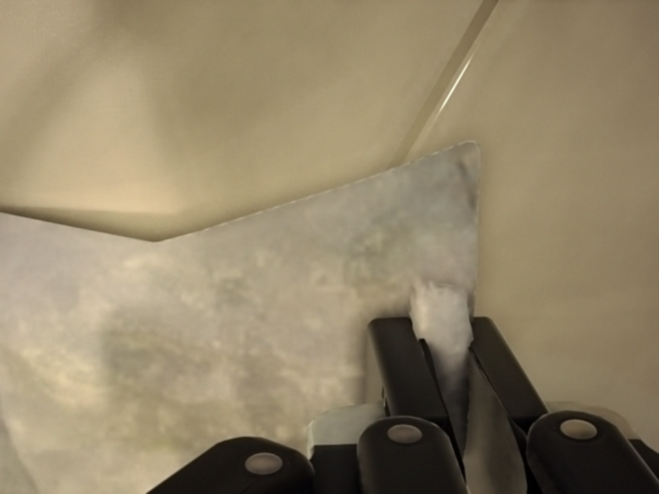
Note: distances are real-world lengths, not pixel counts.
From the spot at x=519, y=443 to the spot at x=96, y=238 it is 8.8 centimetres.
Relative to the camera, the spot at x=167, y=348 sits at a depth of 18.7 centimetres.
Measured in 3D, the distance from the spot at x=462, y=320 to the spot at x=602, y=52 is 7.1 centimetres.
